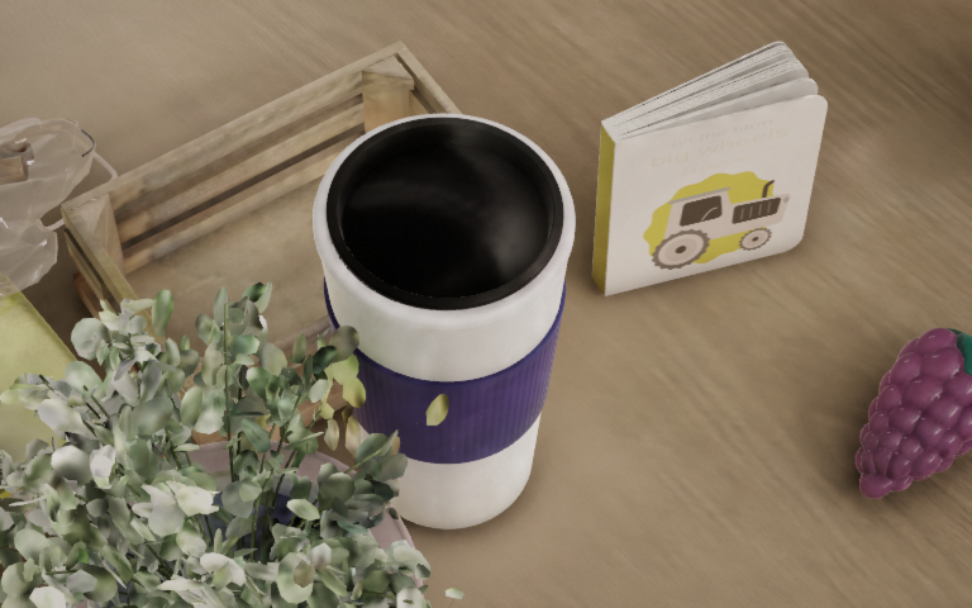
> Would the white book go between two walls 0.04m apart? Write 1 for yes and 0 for no.
0
> Straight-line distance, the white cup at (491,428) to the white book at (733,169)? In metres, please. Digits only.
0.165
> Estimate the camera's range to the white book. In metres, please. Digits only.
0.862
